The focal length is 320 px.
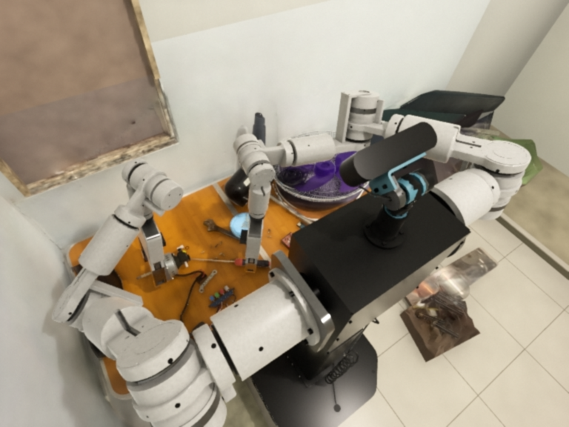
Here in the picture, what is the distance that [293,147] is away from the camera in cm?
82.2

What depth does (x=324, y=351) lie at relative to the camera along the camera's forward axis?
0.687 metres

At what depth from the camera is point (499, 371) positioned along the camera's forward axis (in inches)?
64.77

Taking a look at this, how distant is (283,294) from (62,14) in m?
0.806

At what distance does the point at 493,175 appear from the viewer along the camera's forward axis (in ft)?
2.413

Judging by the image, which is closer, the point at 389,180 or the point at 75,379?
the point at 389,180

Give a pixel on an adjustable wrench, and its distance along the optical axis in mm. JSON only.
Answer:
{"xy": [213, 226], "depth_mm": 1221}

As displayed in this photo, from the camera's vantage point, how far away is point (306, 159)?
838mm

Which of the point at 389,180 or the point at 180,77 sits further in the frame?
the point at 180,77

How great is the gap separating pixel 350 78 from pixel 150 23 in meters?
0.873

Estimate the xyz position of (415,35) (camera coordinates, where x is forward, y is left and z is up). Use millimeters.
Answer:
(1450, -591, 806)

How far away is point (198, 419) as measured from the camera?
1.538ft

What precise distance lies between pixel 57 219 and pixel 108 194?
0.179 m

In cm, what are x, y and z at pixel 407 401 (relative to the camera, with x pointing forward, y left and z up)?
(154.5, -59.4, -90.5)

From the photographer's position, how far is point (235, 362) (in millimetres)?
481

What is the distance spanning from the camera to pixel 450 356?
167.3 cm

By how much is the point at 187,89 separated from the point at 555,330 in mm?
2227

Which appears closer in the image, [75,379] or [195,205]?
[75,379]
